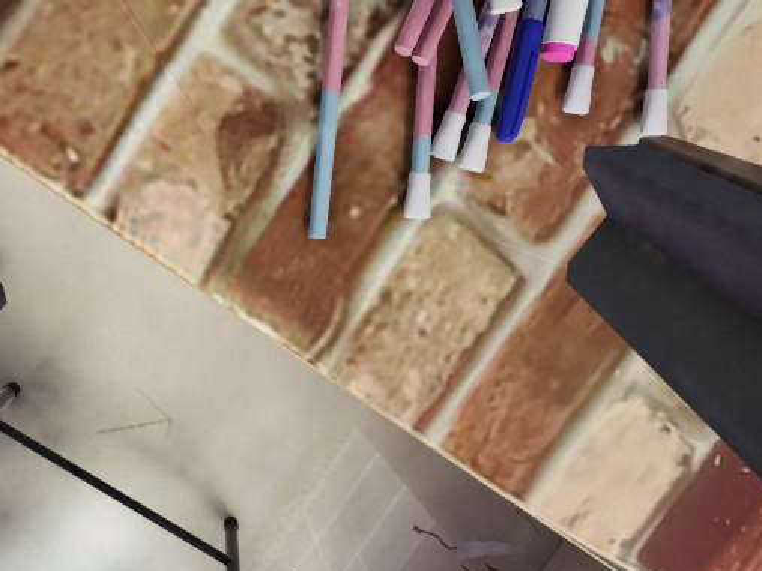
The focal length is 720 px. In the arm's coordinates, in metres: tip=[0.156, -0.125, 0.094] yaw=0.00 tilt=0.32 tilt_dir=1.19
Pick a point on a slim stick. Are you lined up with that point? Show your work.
Slim stick: pixel (426, 51)
Spot straight below the gripper: (230, 220)
Error right in the picture ≈ 0.076 m
Error up in the picture ≈ 0.060 m
Picture right, in the arm's axes = (cos(yaw), sin(yaw)) = (cos(0.00), sin(0.00)) = (1.000, 0.000)
Picture up, in the arm's axes = (-sin(yaw), cos(yaw)) = (0.000, 1.000)
Move = error right * picture right + error up * picture up = 0.076 * (1.000, 0.000) + 0.060 * (0.000, 1.000) = (0.076, 0.060) m
Target = tip + move = (0.156, -0.125) + (0.076, 0.060) = (0.232, -0.065) m
Distance to move = sqrt(0.076^2 + 0.060^2) = 0.097 m
Lined up (within 0.02 m)? 0.097 >= 0.02, so no
